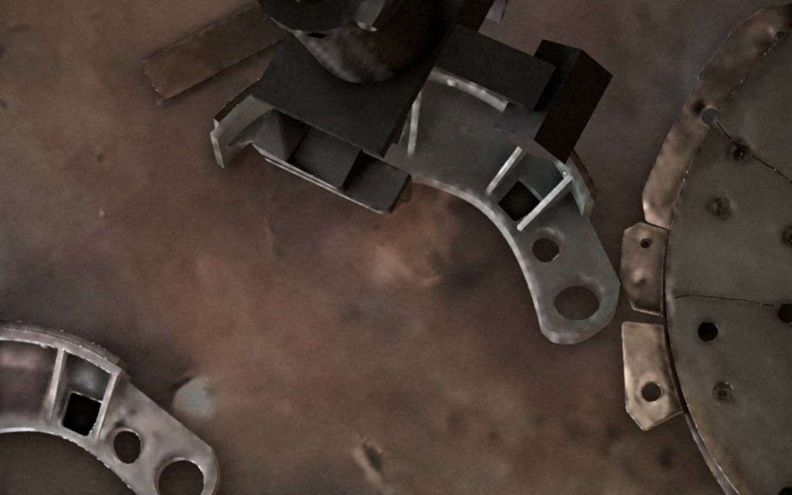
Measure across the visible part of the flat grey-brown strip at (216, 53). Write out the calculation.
Real size ≈ 2.2 cm
Edge pixels: (204, 30), (225, 69)
Size in the image = √((225 − 204)² + (69 − 30)²) = 44 px
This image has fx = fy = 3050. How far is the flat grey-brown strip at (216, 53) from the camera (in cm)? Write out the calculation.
Distance = focal length × real size ÷ size in the image = 3050 × 2.2 ÷ 44 = 152.5 cm
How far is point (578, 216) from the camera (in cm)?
140.4
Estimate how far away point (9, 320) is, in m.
1.39
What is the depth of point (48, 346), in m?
1.40
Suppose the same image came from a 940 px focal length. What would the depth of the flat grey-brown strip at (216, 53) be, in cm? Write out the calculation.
Distance = focal length × real size ÷ size in the image = 940 × 2.2 ÷ 44 = 47.0 cm
